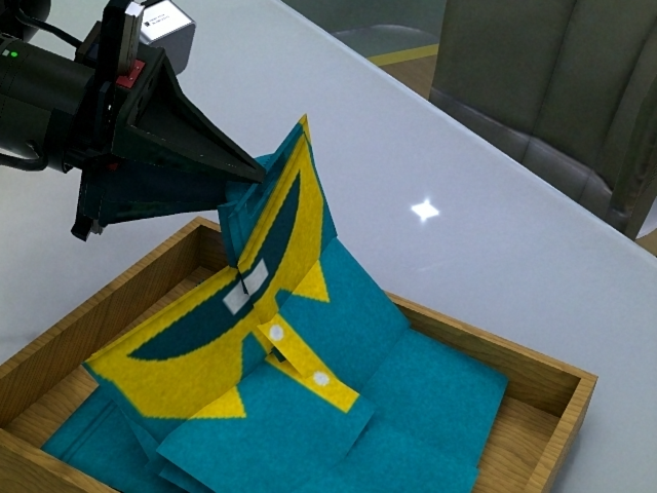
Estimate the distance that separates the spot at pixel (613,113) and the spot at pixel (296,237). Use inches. 24.0 inches
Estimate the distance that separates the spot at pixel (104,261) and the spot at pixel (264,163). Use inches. 8.0 inches
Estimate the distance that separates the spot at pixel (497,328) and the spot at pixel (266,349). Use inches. 7.8 inches
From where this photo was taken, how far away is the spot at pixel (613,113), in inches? 41.5 inches
